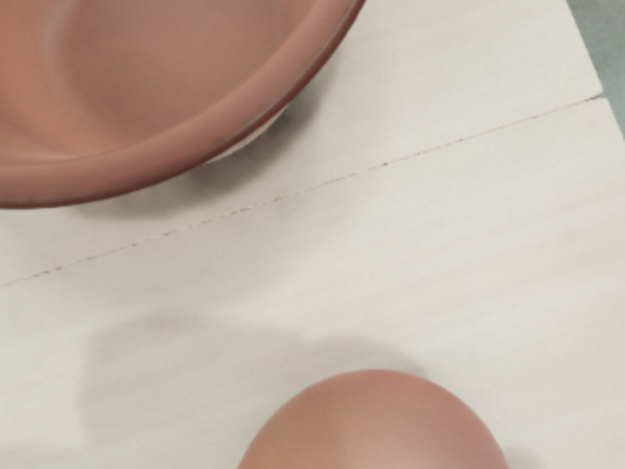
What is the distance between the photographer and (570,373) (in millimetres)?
123

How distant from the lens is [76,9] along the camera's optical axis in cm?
17.3

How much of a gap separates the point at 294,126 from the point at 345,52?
0.035 meters

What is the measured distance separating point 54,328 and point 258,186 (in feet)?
0.291

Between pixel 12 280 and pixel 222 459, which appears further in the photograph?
pixel 12 280

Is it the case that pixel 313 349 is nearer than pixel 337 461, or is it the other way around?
pixel 337 461

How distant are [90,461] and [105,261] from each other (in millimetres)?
70

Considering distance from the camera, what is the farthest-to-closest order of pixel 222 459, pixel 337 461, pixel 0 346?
1. pixel 0 346
2. pixel 222 459
3. pixel 337 461

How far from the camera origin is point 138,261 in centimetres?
15.7

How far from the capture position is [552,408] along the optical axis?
0.400 ft

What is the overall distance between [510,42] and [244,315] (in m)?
0.144

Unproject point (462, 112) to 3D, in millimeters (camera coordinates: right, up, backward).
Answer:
(58, 46, -147)

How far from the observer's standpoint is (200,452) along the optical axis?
14.0 centimetres

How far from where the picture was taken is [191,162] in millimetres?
89

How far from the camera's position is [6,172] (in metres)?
0.094

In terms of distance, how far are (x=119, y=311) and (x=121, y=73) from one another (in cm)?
8.7

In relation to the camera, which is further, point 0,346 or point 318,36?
point 0,346

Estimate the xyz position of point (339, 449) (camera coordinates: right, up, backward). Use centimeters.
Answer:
(0.6, -4.3, -7.5)

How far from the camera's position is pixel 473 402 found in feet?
0.417

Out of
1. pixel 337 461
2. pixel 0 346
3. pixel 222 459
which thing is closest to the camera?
pixel 337 461

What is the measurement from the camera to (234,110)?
0.089 metres

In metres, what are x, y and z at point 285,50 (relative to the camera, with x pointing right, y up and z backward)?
(-0.004, 0.038, -0.089)
